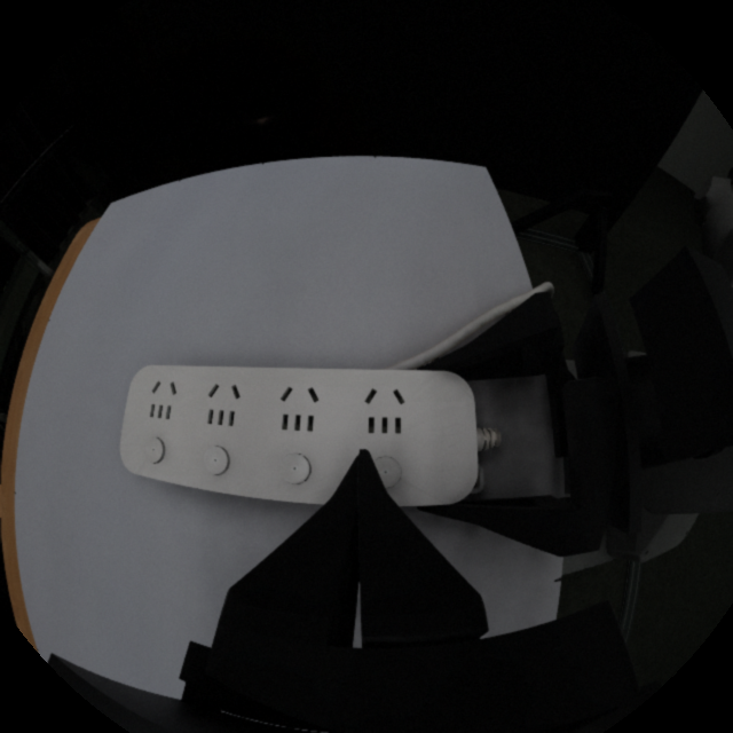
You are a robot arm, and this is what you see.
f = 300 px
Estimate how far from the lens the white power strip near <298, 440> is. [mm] approximately 138 mm
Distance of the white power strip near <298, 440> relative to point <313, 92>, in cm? approximately 138.4 cm
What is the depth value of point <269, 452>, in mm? approximately 136 mm
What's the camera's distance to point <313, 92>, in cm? approximately 85.9 cm
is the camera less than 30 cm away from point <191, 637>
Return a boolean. true
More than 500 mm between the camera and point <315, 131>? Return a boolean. true
